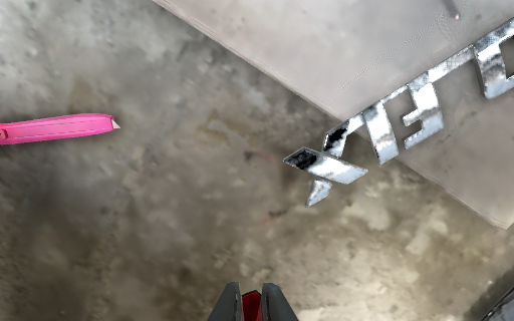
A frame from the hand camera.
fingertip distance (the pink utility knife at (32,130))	21.9cm
